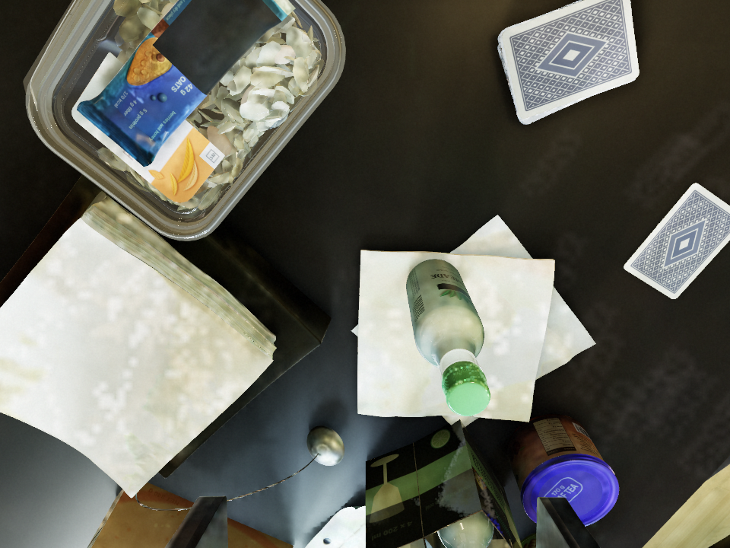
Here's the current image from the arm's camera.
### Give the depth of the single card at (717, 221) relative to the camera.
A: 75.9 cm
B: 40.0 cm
B

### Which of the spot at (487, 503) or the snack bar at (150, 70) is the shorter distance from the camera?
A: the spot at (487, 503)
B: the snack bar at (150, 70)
B

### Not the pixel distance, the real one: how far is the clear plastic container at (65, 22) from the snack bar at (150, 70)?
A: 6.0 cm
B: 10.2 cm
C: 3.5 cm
A

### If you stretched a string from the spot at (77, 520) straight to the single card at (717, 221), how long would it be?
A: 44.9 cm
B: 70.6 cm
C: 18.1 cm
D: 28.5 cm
B

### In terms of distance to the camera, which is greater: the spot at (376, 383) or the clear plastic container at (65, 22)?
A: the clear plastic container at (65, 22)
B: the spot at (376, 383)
B

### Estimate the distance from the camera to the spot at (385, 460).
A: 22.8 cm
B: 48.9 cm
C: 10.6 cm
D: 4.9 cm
B

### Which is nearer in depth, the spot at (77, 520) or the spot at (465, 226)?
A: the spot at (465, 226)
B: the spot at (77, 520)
A

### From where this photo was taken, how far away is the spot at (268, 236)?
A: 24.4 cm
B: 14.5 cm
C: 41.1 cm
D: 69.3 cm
C

